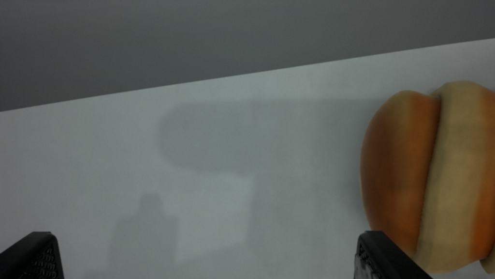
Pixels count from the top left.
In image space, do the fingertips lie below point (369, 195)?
Yes.
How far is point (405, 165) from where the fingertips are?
My estimate: 6.7 cm.
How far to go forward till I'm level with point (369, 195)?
Approx. 3.9 cm.
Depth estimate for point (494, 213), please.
Point (494, 213) sits about 14.3 cm away.
